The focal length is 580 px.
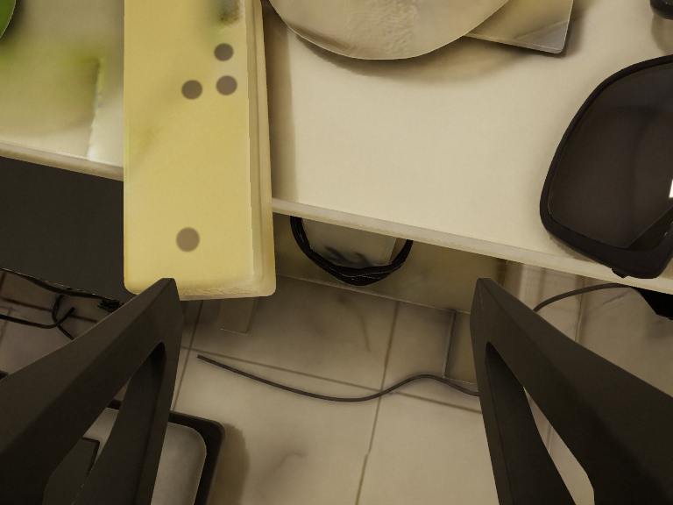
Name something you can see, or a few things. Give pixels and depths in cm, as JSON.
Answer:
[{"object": "thin dark cord", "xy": [240, 373], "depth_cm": 99.4}, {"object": "black cable", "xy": [24, 321], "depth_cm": 83.7}]

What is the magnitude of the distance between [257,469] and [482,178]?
880 mm

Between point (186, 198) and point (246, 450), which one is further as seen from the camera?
point (246, 450)

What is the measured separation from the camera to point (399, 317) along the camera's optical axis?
3.321ft

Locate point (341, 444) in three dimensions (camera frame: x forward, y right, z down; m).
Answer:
(0.971, 0.008, 0.322)

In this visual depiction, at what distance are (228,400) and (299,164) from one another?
857 mm

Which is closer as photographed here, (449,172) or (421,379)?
(449,172)

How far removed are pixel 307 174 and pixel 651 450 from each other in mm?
149

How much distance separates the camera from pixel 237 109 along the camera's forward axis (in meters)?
0.181

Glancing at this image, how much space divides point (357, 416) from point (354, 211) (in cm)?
83.6

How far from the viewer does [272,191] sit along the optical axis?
199mm

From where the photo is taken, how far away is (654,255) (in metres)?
0.161

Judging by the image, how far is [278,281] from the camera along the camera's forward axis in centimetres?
103.2

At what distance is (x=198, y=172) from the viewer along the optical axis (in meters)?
0.176

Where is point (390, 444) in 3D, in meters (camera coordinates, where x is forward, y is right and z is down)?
(0.968, 0.091, 0.323)

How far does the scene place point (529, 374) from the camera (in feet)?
0.319

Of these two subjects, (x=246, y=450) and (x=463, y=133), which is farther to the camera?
(x=246, y=450)

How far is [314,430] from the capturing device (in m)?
0.977
